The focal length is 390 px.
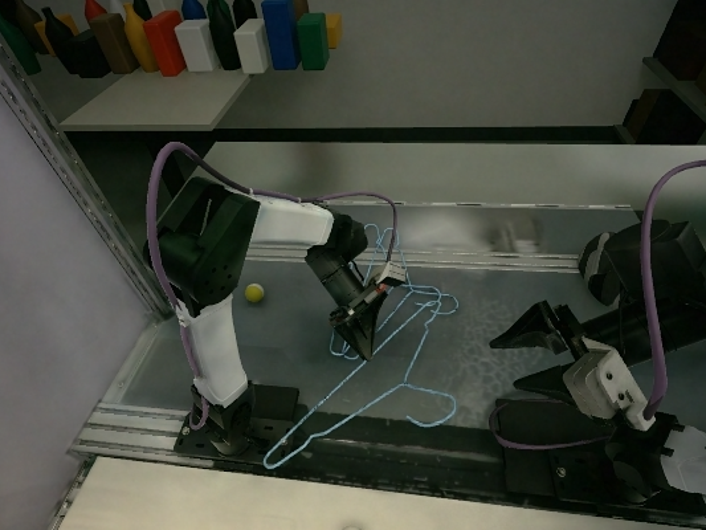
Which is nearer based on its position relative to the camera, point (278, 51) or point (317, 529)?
point (317, 529)

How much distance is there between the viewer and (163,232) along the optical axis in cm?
43.5

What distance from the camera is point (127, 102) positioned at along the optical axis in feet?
5.890

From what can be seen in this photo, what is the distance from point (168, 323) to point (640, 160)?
1454 mm

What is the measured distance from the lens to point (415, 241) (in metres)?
1.005

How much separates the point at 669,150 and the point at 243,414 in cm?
150.4

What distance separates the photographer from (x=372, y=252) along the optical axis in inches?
38.90

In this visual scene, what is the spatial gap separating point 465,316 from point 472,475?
0.313 metres

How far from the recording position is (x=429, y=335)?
2.640 ft

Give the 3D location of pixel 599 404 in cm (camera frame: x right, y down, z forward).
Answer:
(20.4, 11.6, 32.4)

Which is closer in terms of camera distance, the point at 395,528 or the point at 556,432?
the point at 395,528

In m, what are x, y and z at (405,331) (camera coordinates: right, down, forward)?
(0.111, 0.140, 0.815)

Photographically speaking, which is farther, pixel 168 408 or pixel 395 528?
pixel 168 408

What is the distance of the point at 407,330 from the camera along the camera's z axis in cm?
81.7

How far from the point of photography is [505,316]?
82.7 cm

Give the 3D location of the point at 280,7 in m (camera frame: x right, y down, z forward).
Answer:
(-0.328, -1.157, 1.746)

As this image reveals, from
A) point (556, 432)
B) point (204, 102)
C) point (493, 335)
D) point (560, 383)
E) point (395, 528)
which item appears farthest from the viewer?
point (204, 102)

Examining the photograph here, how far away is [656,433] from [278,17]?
1.993 metres

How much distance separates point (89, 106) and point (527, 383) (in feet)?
7.003

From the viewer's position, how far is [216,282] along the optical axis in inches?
16.60

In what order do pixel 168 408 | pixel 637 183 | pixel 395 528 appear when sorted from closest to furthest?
1. pixel 395 528
2. pixel 168 408
3. pixel 637 183

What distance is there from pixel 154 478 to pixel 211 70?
6.378 ft

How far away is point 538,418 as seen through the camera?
0.663 m
